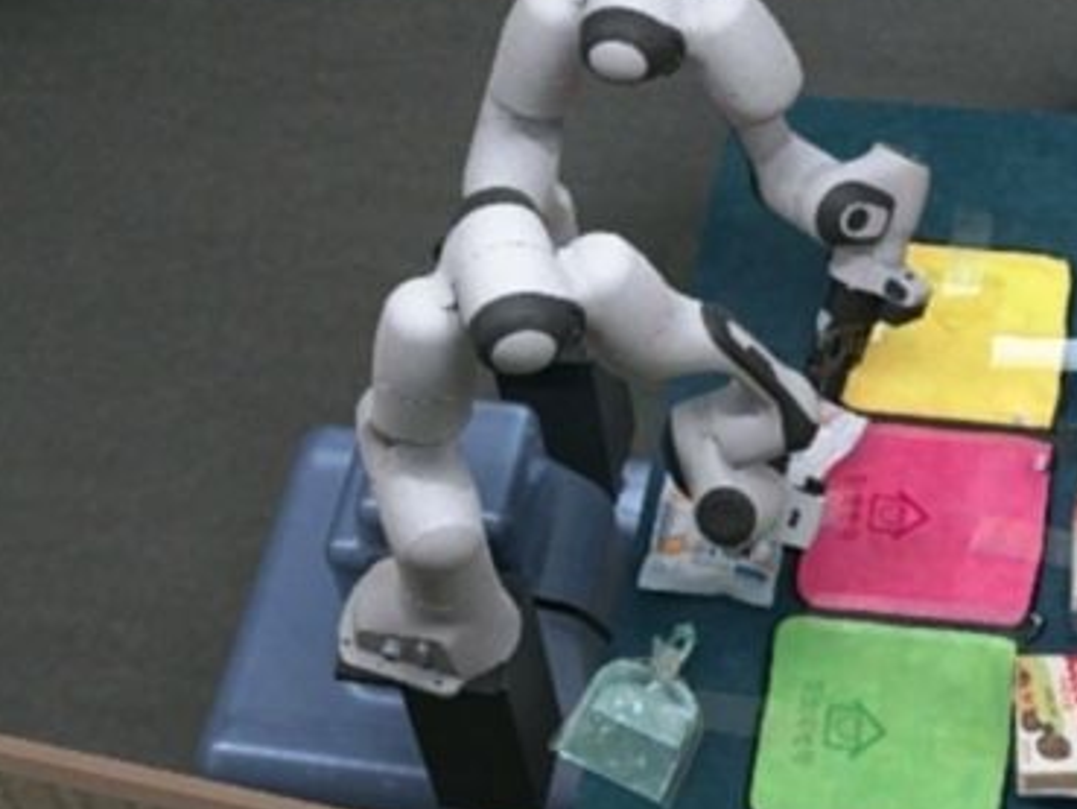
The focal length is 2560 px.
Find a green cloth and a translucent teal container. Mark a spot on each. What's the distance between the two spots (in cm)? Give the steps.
Green cloth: pixel (856, 699), depth ~ 302.9 cm
Translucent teal container: pixel (649, 749), depth ~ 298.2 cm
Difference across the image ~ 25.0 cm
Depth difference = 302.9 - 298.2 = 4.7 cm
Distance = sqrt(difference across the image**2 + depth difference**2) = sqrt(25.0**2 + 4.7**2) = 25.4 cm
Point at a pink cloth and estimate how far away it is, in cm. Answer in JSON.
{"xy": [897, 538], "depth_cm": 316.7}
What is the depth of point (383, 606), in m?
3.066
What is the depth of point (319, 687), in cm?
352.7
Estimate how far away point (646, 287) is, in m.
2.689
